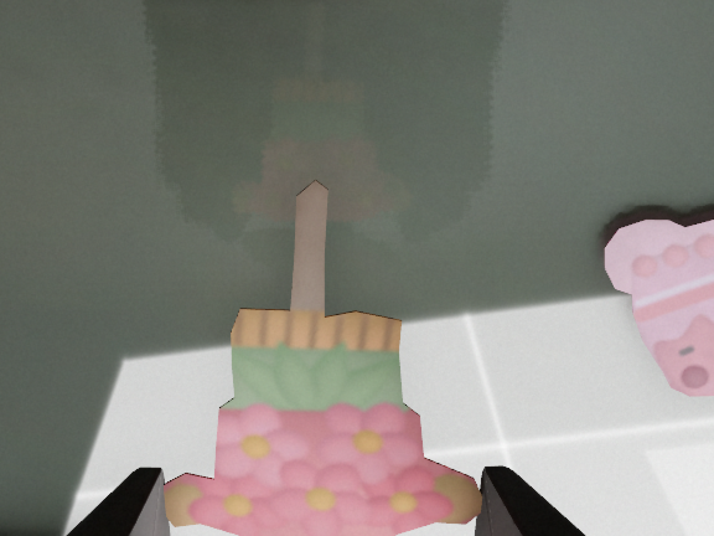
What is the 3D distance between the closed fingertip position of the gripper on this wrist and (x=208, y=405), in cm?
4.9

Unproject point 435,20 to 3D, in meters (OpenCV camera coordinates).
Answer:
(0.011, -0.033, 0.117)

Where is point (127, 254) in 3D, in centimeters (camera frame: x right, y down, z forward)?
(-3.6, -0.2, 13.2)

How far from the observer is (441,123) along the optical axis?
124mm

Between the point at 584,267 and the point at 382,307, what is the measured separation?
0.105 ft

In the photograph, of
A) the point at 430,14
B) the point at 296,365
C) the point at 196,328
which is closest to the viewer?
the point at 296,365

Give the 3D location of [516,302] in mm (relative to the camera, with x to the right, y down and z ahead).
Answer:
(25, 5, 139)

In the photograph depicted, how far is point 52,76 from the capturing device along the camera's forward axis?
119 mm

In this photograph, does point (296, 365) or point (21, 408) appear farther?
point (21, 408)

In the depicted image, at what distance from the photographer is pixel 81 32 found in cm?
11.6

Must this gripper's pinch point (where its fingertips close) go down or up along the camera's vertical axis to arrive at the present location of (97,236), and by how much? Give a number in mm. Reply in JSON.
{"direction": "up", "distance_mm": 33}

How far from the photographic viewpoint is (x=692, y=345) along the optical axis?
0.140 metres

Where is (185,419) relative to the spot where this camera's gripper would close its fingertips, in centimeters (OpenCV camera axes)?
(-2.6, -0.2, 4.5)

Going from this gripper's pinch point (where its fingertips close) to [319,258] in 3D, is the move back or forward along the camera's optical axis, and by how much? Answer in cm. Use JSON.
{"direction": "back", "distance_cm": 1.7}

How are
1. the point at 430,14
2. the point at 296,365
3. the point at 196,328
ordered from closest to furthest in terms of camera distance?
the point at 296,365
the point at 430,14
the point at 196,328

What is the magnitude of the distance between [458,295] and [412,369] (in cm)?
1.5

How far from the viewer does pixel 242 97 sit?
0.397 ft

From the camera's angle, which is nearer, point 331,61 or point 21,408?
point 331,61

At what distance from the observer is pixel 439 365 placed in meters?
0.144

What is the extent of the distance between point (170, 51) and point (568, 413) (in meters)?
0.088

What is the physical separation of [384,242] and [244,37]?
0.122 ft

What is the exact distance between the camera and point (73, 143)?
12.3cm

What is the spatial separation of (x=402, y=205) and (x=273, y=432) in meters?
0.047

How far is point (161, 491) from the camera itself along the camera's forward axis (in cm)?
9.6

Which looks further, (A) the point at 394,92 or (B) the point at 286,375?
(A) the point at 394,92

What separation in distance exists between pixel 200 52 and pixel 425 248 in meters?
0.045

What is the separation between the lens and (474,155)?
0.127 metres
